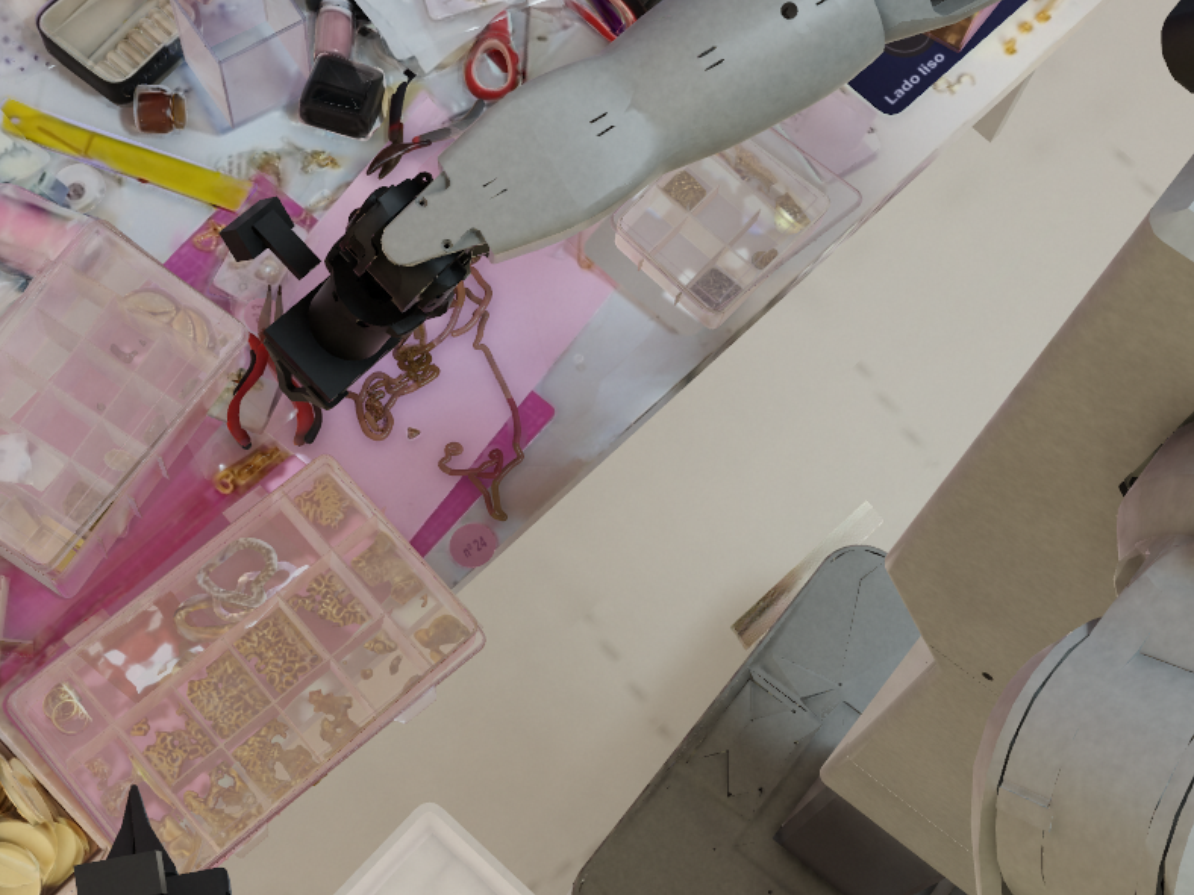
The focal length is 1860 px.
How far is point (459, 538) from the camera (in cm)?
137.0
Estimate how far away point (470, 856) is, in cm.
182.6
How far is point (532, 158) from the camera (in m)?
1.119
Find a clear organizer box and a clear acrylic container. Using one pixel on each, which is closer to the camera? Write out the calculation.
Clear organizer box: at (215, 765), depth ≈ 126.7 cm
Clear acrylic container: at (250, 28), depth ≈ 151.4 cm
Compare the depths: 126.7 < 151.4
Closer to the camera: clear organizer box
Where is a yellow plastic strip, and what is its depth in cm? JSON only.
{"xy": [153, 171], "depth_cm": 146.4}
